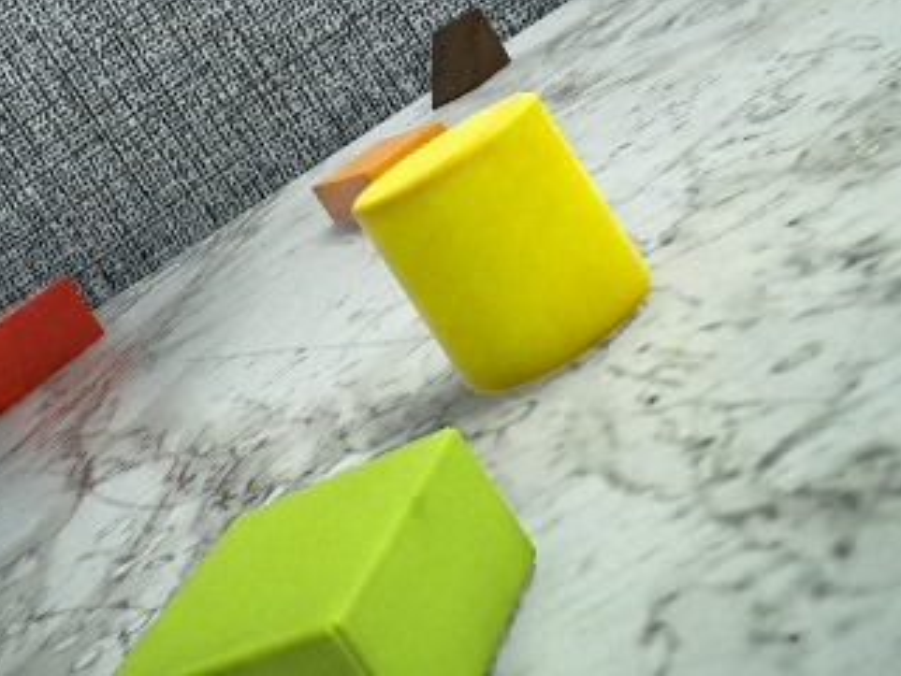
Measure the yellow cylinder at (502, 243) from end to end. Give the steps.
Physical size ~ 3.6 cm
Endpoints: (434, 140), (578, 358)
Size in pixels = sqrt((578 - 434)**2 + (358 - 140)**2) = 261 px
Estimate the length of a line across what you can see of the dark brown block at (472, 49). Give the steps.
Physical size ~ 3.2 cm
Endpoints: (432, 73), (496, 35)
Size in pixels = sqrt((496 - 432)**2 + (73 - 35)**2) = 74 px
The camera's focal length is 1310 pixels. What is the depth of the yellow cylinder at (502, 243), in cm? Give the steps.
Distance = focal length * physical size / size in pixels = 1310 * 3.6 / 261 = 18.1 cm
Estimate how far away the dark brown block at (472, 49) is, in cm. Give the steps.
Distance = focal length * physical size / size in pixels = 1310 * 3.2 / 74 = 56.6 cm
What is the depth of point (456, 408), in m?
0.181
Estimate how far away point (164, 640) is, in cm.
11.7
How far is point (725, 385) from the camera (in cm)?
13.5
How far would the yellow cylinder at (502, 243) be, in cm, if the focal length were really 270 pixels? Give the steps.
Distance = focal length * physical size / size in pixels = 270 * 3.6 / 261 = 3.7 cm
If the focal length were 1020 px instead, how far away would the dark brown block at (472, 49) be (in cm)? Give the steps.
Distance = focal length * physical size / size in pixels = 1020 * 3.2 / 74 = 44.1 cm
